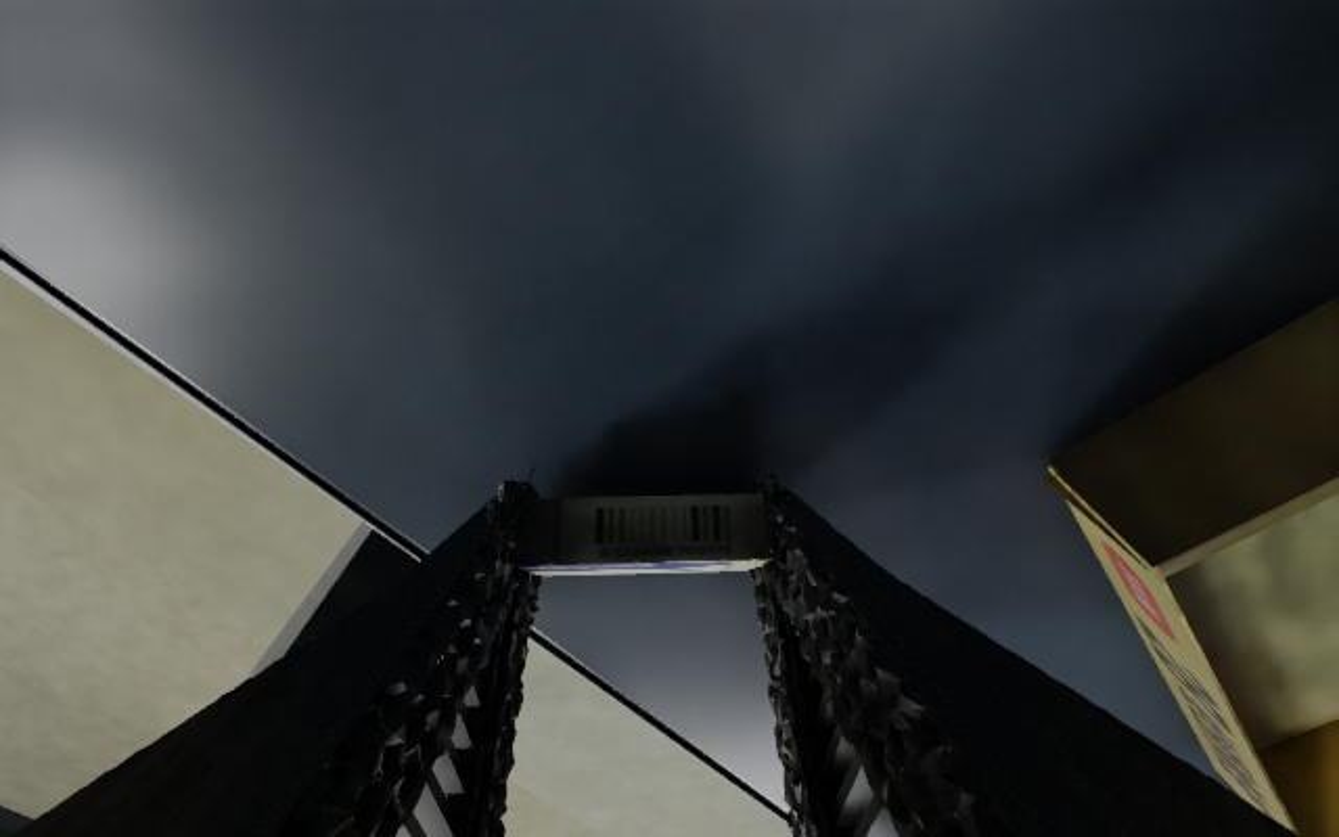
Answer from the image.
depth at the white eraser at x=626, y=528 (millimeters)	88
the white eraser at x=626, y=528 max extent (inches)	1.5
